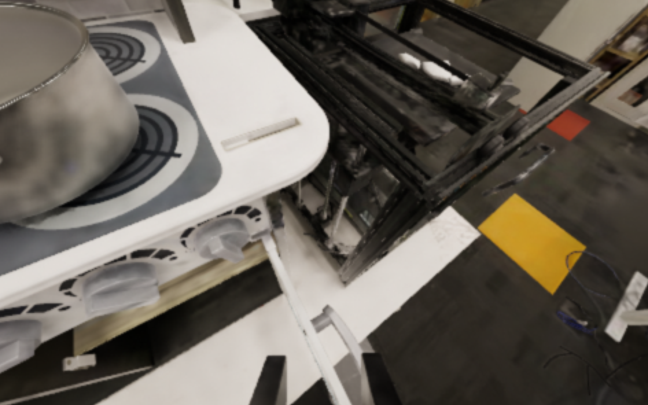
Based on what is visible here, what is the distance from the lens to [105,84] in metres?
0.11

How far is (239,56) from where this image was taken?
0.21 meters

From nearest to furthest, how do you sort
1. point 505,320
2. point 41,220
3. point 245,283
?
point 41,220
point 245,283
point 505,320

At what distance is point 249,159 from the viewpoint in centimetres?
14.3

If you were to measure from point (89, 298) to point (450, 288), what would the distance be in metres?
1.80

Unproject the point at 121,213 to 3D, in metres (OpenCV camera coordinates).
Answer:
(-0.113, 0.006, 0.115)

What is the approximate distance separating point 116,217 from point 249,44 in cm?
20.7

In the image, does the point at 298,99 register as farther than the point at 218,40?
No

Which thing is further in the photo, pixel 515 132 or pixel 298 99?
pixel 515 132

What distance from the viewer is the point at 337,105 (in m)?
0.25

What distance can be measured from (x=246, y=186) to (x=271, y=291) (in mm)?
442

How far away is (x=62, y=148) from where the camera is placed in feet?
0.31

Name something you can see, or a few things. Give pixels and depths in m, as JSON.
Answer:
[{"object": "hob knob", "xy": [131, 287], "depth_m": 0.143}, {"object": "oven door", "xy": [294, 304], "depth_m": 0.192}]

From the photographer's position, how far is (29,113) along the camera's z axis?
0.08 meters

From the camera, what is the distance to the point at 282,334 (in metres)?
0.53

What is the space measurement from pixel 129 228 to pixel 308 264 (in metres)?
0.55

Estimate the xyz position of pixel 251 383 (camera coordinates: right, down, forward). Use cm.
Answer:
(-16.5, 41.0, 47.8)

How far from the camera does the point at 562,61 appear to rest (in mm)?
365
